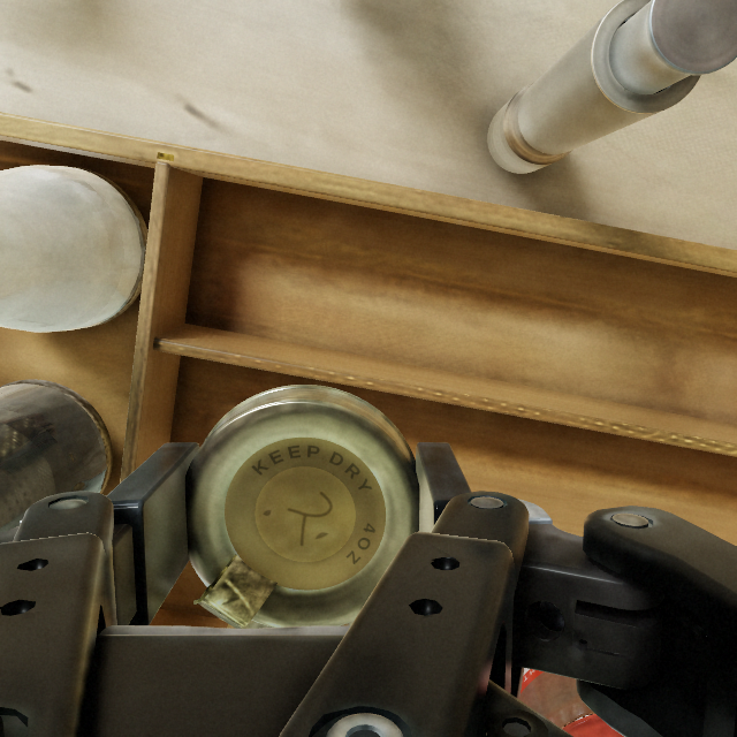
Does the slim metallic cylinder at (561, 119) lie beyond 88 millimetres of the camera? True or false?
True.
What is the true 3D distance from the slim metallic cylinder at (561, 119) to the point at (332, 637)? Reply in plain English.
Estimated: 154 millimetres.
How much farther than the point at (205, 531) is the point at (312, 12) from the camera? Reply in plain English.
My estimate is 130 millimetres.
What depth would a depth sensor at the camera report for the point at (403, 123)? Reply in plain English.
Close to 271 millimetres.
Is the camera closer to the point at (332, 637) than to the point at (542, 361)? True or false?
True.
